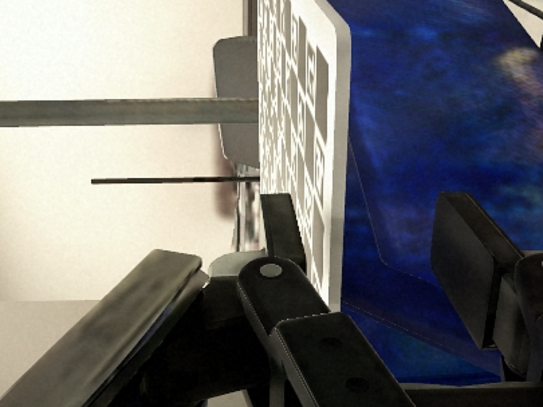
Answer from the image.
Prompt: How far forward along the gripper's pointing direction does the checkerboard calibration board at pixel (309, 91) sit relative to the gripper's fingertips, in mm? Leave out the unit.
Response: 27

Prompt: What's the fingertip-to-target distance if the target is the spot at pixel (502, 208), in mm? Leave out the unit.
Response: 100

Prompt: Move the jaws to point at the checkerboard calibration board: how far each way, in mm? Leave out the unit. Use signs: + is left and up.
Response: [11, 28]

